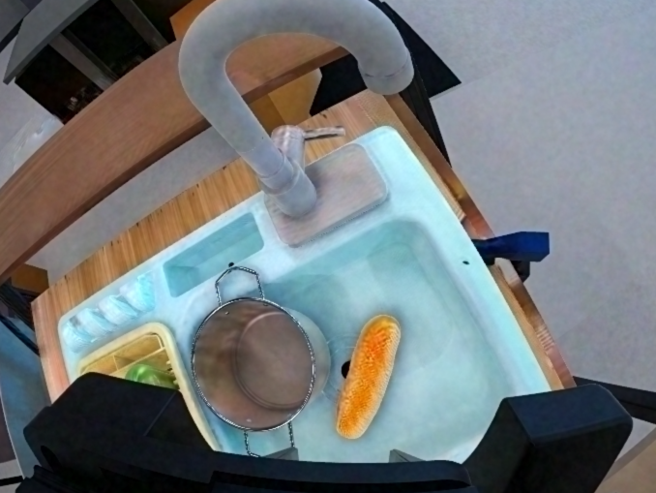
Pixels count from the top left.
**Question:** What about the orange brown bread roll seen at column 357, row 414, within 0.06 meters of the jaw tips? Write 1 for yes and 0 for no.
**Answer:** 0

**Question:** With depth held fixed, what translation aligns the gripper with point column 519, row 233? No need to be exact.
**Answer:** Move 0.14 meters to the right and 0.05 meters up.

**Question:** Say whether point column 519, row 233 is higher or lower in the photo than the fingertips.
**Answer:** In the photo, point column 519, row 233 appears higher than the fingertips.

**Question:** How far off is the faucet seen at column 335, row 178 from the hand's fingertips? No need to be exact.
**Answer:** Around 0.19 meters to the faucet seen at column 335, row 178.

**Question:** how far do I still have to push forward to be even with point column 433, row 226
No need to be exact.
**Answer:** 0.14 meters along the approach axis.

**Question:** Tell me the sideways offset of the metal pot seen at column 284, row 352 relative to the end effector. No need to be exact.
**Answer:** Just about 0.05 meters to the left.

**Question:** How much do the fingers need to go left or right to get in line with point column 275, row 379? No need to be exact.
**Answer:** It comes to 0.06 meters to the left.

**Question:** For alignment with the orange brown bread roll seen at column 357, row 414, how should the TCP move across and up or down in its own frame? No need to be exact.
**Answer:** Aligning the claw with the orange brown bread roll seen at column 357, row 414 in gripper coordinates takes 0.01 meters to the right and 0.07 meters down.

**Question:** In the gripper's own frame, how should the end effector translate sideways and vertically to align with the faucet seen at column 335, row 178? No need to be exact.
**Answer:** In the gripper's frame, pointing the fingers straight at the faucet seen at column 335, row 178 calls for a shift of 0.01 meters to the left and 0.10 meters up.

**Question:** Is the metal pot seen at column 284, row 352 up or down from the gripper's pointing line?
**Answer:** In the gripper's own frame, pointing straight at the metal pot seen at column 284, row 352 requires the gripper to move down.

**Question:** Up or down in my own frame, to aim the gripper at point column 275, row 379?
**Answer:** For pointing at point column 275, row 379, the required vertical shift in the end effector's frame is down.

